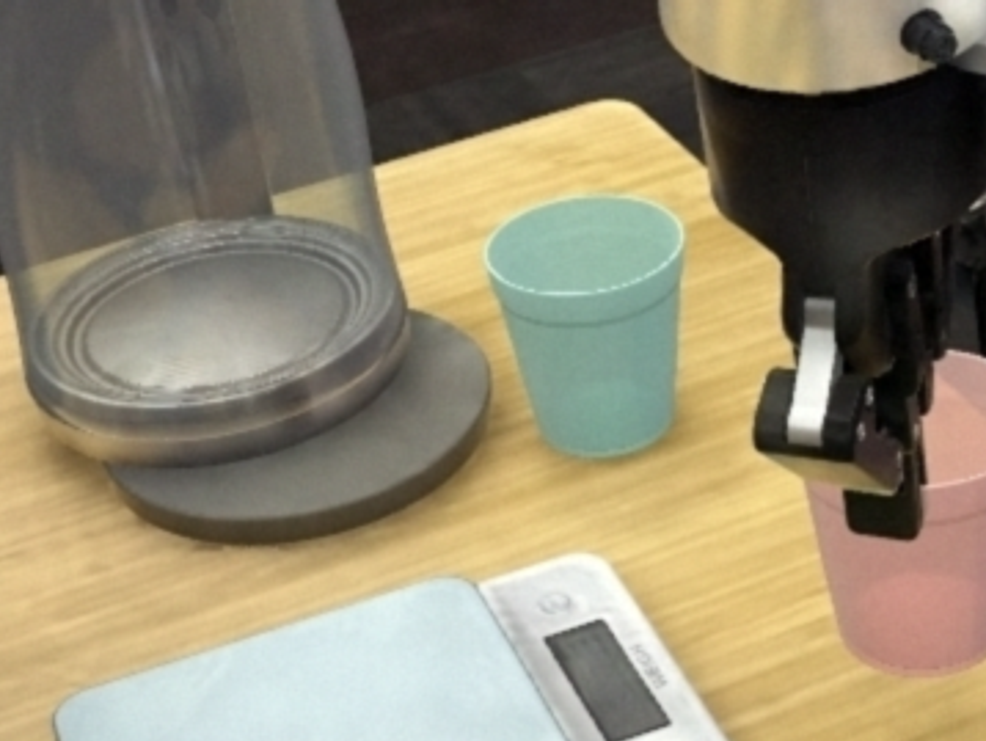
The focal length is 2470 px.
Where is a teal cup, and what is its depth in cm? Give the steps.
Location: (579, 381)
Opposite edges: (583, 196), (583, 456)
Span in pixels = 456 - 196 = 260 px
Physical span ≈ 10.4 cm
Depth = focal length * physical span / span in pixels = 2470 * 10.4 / 260 = 98.8 cm
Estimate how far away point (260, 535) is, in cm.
93.7
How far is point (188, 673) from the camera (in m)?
0.841
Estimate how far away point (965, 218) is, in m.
1.072
